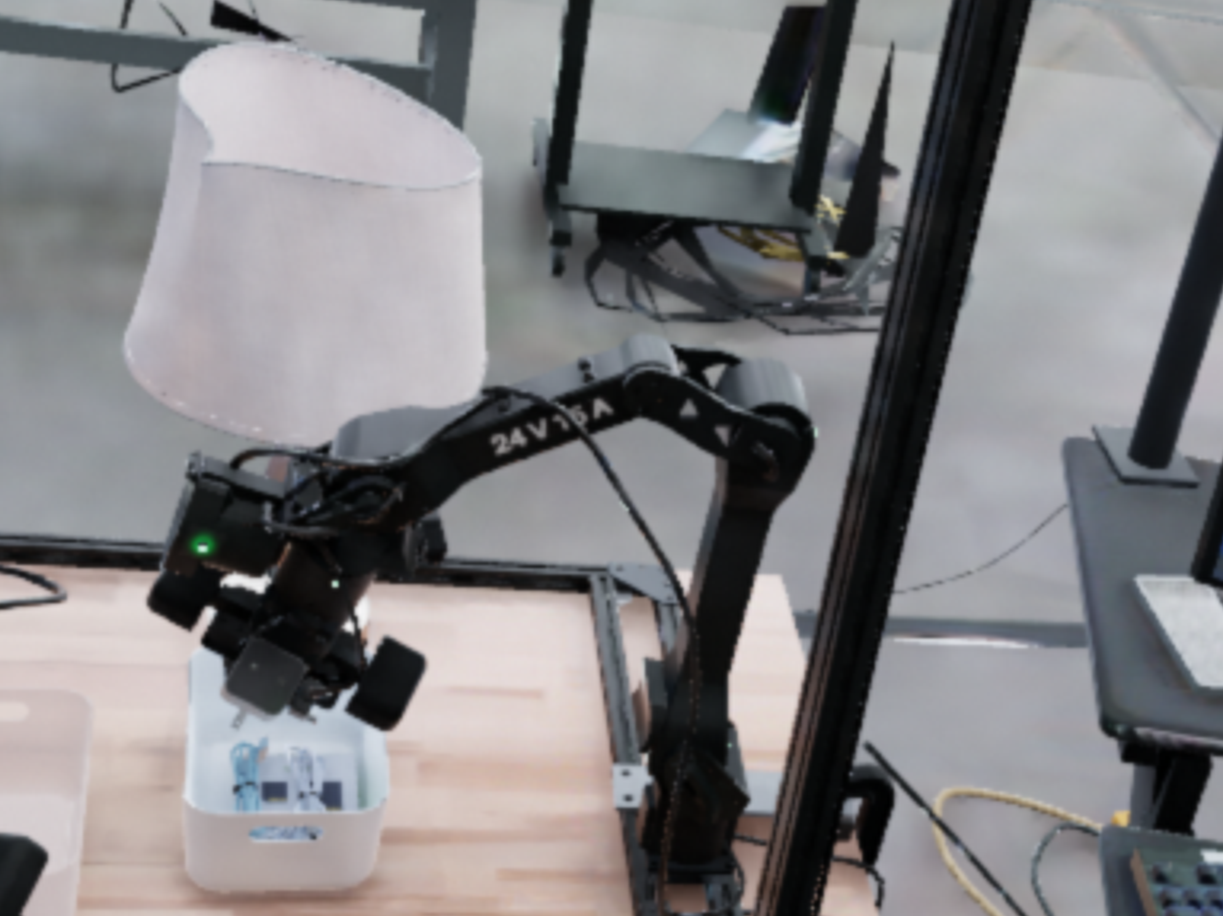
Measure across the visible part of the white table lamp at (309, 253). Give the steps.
Physical span ~ 22.7 cm
Edges: (160, 221), (481, 290)
Span in the image = sqrt((481 - 160)**2 + (290 - 221)**2) = 328 px
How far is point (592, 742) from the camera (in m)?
1.667
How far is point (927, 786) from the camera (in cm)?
306.6
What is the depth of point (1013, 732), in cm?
322.6
